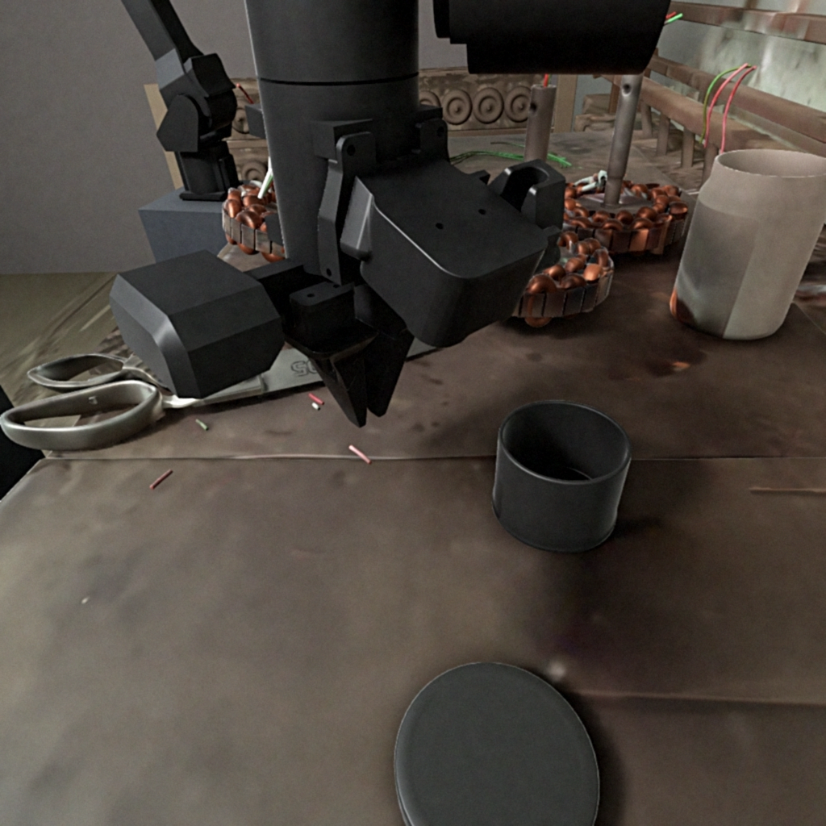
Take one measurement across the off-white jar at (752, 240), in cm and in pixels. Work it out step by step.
True size ≈ 13.0 cm
Edges: (727, 338), (777, 150)
Apparent size = √((777 − 727)² + (338 − 150)²) = 195 px
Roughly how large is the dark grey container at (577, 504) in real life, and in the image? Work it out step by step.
True size ≈ 7.3 cm
Edges: (539, 550), (574, 402)
Apparent size = √((574 − 539)² + (550 − 402)²) = 152 px
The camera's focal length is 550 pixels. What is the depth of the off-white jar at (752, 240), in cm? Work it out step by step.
Distance from the camera = focal length × true size / apparent size = 550 × 13.0 / 195 = 36.7 cm
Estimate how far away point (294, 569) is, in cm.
24.7
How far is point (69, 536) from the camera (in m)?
0.269
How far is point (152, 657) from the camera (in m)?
0.216
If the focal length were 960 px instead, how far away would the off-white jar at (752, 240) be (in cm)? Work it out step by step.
Distance from the camera = focal length × true size / apparent size = 960 × 13.0 / 195 = 64.0 cm
